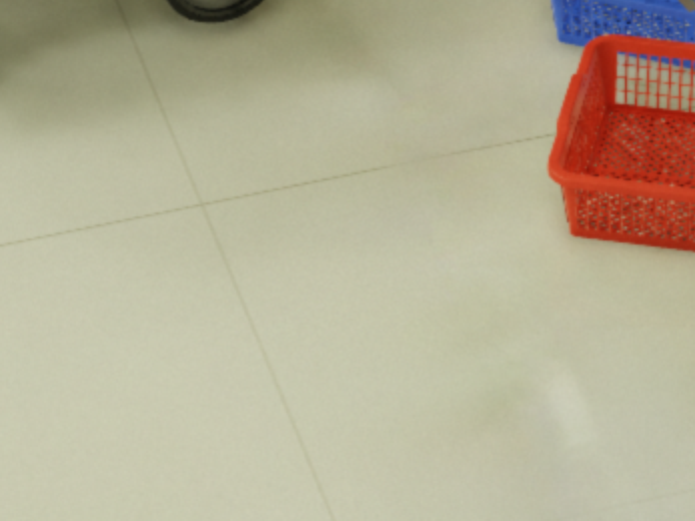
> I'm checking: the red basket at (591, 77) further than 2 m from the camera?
Yep.
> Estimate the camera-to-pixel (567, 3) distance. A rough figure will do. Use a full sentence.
The camera is separated from pixel (567, 3) by 4.5 m.
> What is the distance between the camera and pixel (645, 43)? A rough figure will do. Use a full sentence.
The camera is separated from pixel (645, 43) by 4.3 m.
